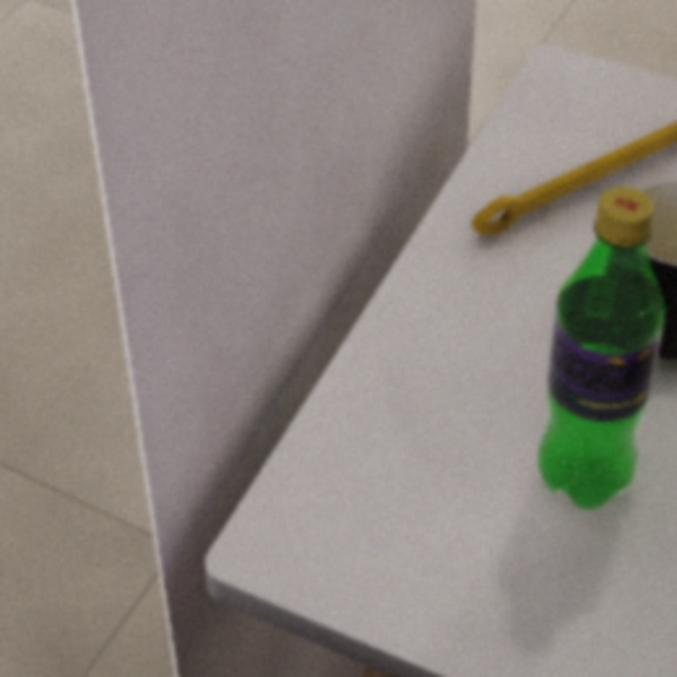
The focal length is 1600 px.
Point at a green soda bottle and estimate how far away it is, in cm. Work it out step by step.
Pixel: (589, 410)
Endpoints: (552, 340), (658, 356)
Apparent size = √((658 - 552)² + (356 - 340)²) = 107 px
True size ≈ 6.0 cm
Distance from the camera = focal length × true size / apparent size = 1600 × 6.0 / 107 = 89.7 cm
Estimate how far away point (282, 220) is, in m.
1.053
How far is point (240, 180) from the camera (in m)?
0.962
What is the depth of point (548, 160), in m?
1.257
